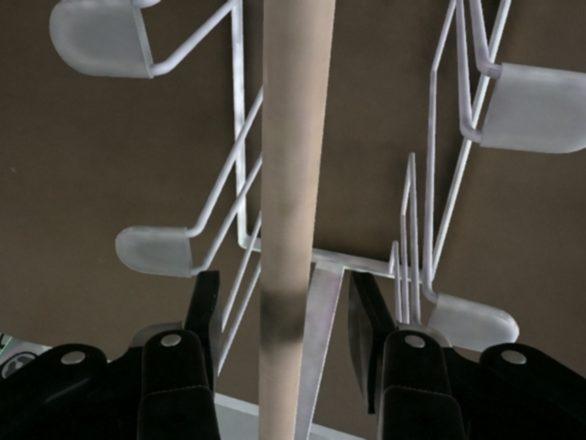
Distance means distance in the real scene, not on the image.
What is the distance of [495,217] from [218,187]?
20.1cm

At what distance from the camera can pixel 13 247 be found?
1.412ft

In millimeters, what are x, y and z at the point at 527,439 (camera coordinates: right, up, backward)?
(45, -42, -99)

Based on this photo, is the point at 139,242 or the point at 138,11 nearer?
the point at 138,11

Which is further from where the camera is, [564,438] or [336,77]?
[336,77]

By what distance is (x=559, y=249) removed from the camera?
31.0 centimetres

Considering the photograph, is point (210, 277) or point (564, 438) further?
point (210, 277)

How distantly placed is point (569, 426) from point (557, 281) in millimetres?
267

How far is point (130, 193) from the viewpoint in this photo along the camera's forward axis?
364 millimetres

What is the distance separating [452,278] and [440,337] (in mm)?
235

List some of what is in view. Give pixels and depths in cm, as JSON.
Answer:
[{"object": "white wire cup holder", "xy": [78, 27], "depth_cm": 11.9}]

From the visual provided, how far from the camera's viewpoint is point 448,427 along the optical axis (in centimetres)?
7.5

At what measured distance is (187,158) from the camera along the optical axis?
33.4cm

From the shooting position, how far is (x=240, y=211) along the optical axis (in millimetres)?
330

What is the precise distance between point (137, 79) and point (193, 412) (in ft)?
0.888

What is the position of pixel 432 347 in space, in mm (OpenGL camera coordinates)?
(29, -26, -104)

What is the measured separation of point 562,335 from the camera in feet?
1.142

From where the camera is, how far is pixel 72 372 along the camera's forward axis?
0.302ft
